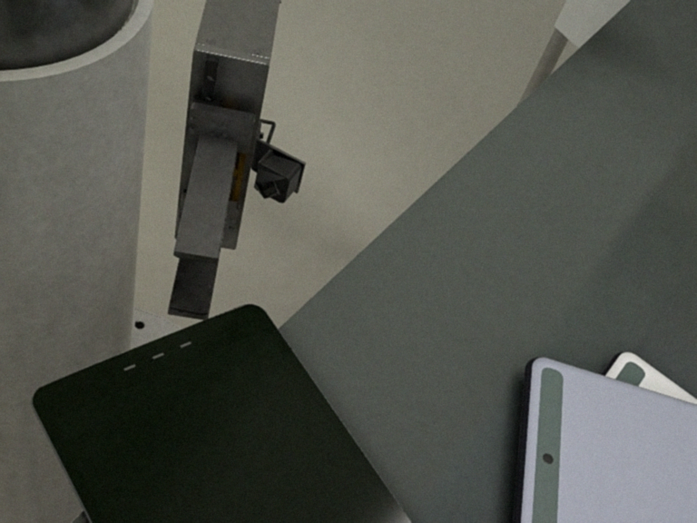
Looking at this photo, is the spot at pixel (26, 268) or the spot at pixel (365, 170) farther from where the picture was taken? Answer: the spot at pixel (365, 170)
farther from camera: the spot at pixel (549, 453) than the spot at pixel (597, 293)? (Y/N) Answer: N
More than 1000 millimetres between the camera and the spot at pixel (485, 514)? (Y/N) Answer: N
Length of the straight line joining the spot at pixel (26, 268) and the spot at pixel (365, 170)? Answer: around 1249 millimetres
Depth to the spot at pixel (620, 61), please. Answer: around 746 millimetres
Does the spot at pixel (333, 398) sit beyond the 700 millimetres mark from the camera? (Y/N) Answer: N
